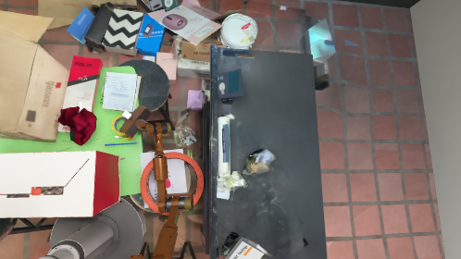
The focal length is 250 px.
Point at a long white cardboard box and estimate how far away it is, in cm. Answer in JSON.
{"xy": [2, 192], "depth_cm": 94.6}
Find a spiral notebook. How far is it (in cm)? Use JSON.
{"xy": [119, 95], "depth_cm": 130.0}
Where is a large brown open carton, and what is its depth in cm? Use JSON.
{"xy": [21, 88], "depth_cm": 96.1}
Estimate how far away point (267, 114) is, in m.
1.042
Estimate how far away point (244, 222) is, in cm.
95.5
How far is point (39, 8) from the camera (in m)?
2.014
